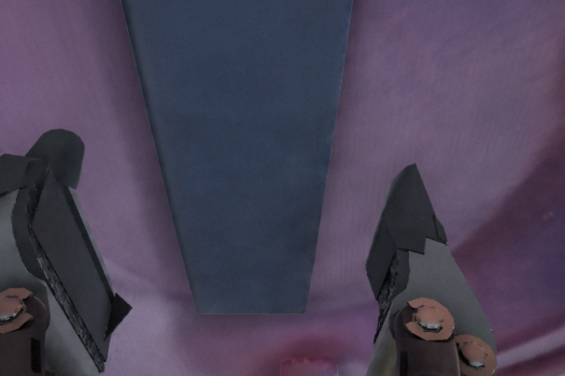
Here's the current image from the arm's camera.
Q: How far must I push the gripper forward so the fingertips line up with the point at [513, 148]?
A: 19 millimeters
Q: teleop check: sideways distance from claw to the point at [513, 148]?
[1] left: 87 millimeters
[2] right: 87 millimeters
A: [2]
